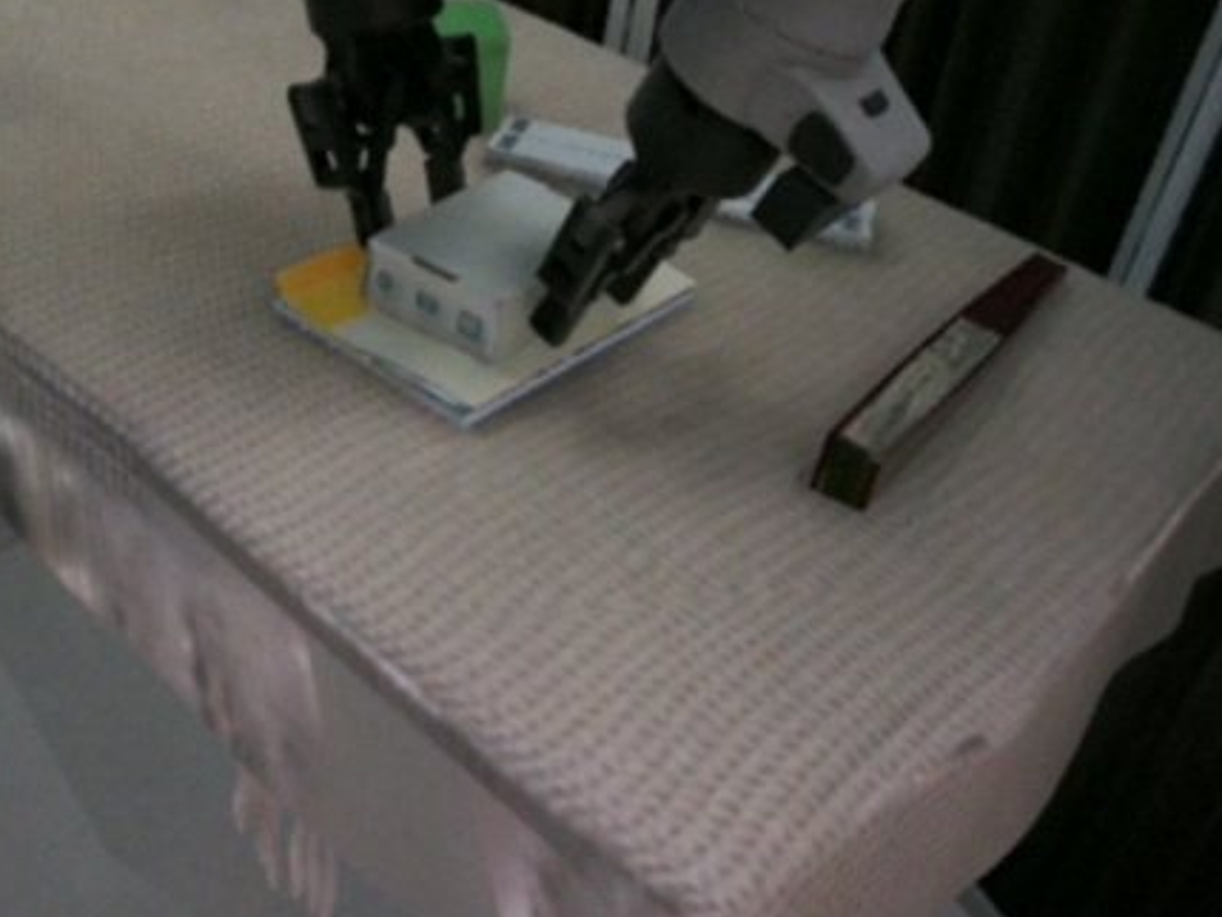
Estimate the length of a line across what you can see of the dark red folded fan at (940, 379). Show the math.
Actual size ≈ 3.8 cm
Endpoints: (912, 352), (964, 401)
Size in pixels = √((964 − 912)² + (401 − 352)²) = 71 px
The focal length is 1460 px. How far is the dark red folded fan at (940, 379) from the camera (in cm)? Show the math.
Depth = focal length × actual size / size in pixels = 1460 × 3.8 / 71 = 78.1 cm
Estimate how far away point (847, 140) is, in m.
0.620
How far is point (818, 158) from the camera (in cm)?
63.1
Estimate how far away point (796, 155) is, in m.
0.635
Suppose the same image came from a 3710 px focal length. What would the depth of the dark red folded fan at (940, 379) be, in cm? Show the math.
Depth = focal length × actual size / size in pixels = 3710 × 3.8 / 71 = 198.6 cm
